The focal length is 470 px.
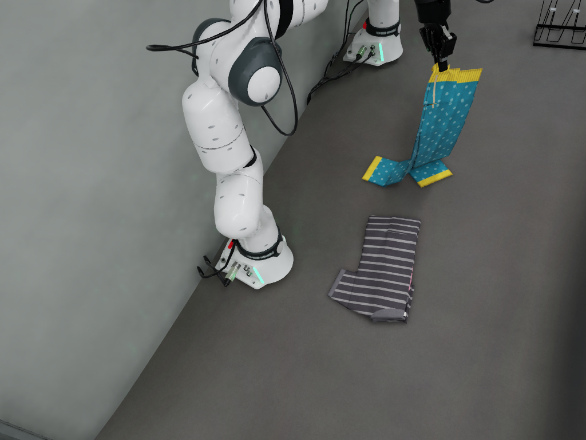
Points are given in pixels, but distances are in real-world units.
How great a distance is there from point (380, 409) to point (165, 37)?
100.6 centimetres

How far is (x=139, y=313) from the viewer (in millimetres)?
1256

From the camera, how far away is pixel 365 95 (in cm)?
179.0

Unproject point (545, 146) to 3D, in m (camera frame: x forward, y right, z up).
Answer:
(1.492, 0.806, 0.233)

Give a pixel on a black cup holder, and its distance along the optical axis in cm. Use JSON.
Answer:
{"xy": [549, 45], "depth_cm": 176.7}

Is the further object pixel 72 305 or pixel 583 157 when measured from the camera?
pixel 583 157

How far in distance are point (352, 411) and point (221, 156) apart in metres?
0.674

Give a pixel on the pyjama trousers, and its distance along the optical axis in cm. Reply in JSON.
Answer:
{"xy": [438, 122], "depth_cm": 125.5}

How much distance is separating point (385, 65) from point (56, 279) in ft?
4.788

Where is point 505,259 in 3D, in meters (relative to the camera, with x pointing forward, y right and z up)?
(1.282, 0.584, -0.108)

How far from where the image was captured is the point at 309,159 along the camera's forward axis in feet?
5.369

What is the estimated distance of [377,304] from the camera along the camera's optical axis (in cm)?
124.9

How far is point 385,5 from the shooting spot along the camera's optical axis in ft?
5.487

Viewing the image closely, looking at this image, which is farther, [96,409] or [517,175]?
[517,175]

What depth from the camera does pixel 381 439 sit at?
42.02 inches

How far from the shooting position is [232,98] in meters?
0.914

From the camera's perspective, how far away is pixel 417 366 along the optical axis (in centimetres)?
115.1

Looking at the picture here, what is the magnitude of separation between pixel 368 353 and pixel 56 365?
733mm

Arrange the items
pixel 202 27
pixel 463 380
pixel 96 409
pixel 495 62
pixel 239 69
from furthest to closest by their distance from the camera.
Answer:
pixel 495 62
pixel 96 409
pixel 463 380
pixel 202 27
pixel 239 69
